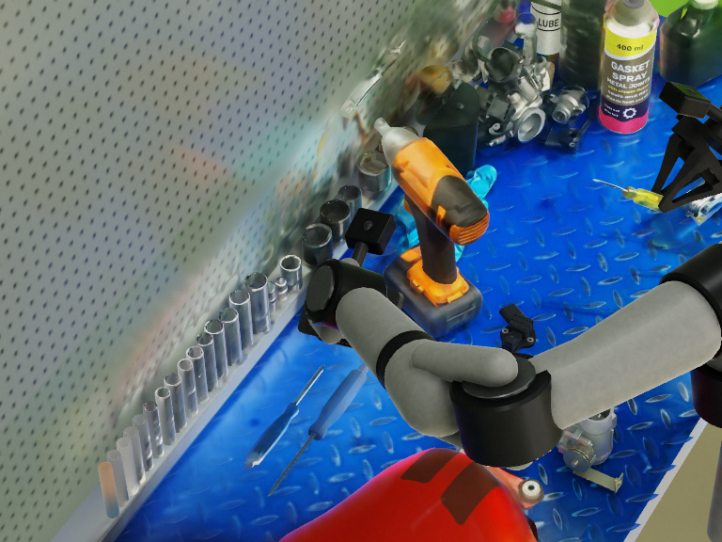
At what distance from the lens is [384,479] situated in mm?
2122

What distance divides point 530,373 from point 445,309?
0.639m

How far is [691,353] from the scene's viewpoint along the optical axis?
1.824m

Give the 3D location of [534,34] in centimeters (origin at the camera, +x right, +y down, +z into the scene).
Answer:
(22.4, -30.6, 274.3)

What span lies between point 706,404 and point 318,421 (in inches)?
22.10

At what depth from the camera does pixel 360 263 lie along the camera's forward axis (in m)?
2.187

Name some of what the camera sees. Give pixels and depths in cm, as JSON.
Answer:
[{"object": "orange cordless drill", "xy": [430, 274], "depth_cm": 241.6}, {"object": "blue screwdriver", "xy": [268, 439], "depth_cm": 233.8}, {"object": "yellow screwdriver", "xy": [637, 199], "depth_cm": 238.5}]

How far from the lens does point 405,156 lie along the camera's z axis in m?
2.334

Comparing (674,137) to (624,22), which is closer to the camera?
(674,137)

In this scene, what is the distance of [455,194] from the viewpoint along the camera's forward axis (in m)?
2.298

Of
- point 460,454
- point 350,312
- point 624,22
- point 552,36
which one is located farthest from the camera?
point 552,36

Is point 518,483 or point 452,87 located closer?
point 518,483

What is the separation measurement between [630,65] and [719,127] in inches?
9.82

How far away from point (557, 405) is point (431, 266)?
0.637m

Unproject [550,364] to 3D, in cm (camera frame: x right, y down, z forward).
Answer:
(16.0, 7.9, 179.4)

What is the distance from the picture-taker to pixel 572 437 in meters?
2.290

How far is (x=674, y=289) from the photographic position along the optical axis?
1.838m

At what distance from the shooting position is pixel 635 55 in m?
2.591
